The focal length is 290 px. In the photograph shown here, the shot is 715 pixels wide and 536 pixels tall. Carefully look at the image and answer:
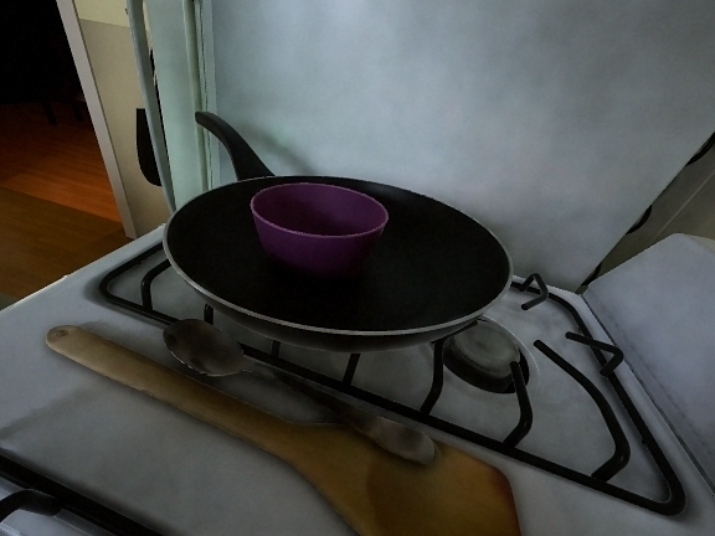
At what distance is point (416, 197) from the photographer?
1.114 feet

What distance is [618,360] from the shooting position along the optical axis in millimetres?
278

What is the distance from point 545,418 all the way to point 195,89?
61.0 centimetres

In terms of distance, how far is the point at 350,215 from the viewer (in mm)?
306

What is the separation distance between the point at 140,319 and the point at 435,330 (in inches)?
8.55

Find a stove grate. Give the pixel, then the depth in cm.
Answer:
[31,500], 10.8 cm

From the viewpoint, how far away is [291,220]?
0.987 ft

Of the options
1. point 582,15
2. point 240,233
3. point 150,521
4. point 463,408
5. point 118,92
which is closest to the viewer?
point 150,521

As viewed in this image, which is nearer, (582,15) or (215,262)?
(215,262)

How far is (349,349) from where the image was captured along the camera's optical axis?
150 mm

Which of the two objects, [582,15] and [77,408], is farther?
[582,15]

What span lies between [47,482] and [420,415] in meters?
0.206

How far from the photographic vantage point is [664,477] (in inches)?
8.63

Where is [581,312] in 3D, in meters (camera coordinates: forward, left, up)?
(0.365, -0.256, -0.051)

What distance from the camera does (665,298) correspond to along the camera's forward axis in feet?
1.017

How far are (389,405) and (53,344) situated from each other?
22.7cm

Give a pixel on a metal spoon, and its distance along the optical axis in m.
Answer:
(225, 355), 0.202 m

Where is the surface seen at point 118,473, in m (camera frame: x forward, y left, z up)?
(0.137, 0.122, -0.104)

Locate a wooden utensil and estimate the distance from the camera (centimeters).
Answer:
(363,499), 15.2 centimeters

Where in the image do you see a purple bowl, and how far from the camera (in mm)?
[322,247], 211 mm

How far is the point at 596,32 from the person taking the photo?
0.331 meters
